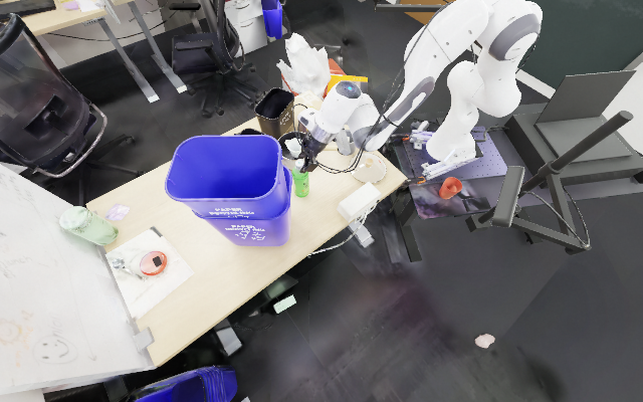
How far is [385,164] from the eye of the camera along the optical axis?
120.6cm

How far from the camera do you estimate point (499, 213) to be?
1.909 feet

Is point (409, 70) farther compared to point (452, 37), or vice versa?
point (409, 70)

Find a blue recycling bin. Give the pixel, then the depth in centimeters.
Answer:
(233, 174), 86.9 centimeters

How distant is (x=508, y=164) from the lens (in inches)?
50.33

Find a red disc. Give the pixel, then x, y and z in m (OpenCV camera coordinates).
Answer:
(148, 267), at (-0.627, 0.242, 0.955)

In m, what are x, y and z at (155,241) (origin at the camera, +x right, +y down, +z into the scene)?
(-0.642, 0.157, 1.020)

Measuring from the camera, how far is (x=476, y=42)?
1057 millimetres

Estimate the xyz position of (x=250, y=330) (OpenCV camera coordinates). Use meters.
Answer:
(-0.415, 0.756, 1.546)

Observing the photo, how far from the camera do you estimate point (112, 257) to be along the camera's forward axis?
98.8 centimetres

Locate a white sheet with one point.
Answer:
[141,245]

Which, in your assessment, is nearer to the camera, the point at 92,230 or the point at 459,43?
the point at 459,43

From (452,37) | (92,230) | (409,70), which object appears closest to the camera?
(452,37)

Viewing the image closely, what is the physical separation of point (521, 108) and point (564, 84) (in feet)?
1.14

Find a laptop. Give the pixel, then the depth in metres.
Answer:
(563, 112), 1.230 metres

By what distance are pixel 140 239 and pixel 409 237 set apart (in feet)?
4.87

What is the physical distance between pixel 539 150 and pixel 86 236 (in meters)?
1.87

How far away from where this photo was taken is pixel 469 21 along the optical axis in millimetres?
581

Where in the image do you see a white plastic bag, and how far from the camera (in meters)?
(301, 60), 1.506 meters

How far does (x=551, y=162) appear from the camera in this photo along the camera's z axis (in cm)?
77.7

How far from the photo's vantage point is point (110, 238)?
1.00m

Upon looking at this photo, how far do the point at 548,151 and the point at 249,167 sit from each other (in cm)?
131.3
